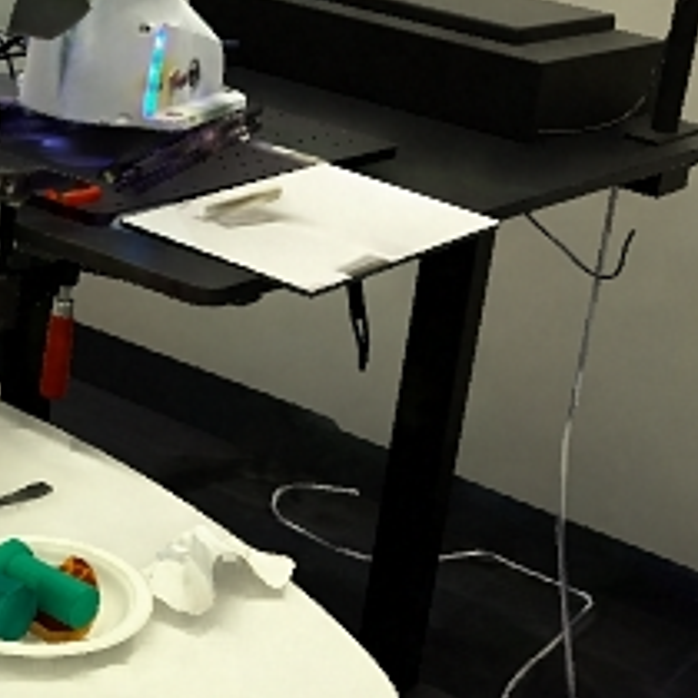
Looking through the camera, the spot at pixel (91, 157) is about 164 centimeters away.
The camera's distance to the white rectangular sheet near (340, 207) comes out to 160 centimeters.
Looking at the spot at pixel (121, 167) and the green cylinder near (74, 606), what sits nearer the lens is the green cylinder near (74, 606).
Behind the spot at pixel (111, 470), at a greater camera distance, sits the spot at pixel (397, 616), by 104 centimeters.
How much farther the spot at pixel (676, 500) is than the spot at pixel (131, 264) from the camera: 146 centimeters.
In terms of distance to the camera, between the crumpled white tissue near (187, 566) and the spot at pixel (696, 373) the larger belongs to the spot at pixel (696, 373).
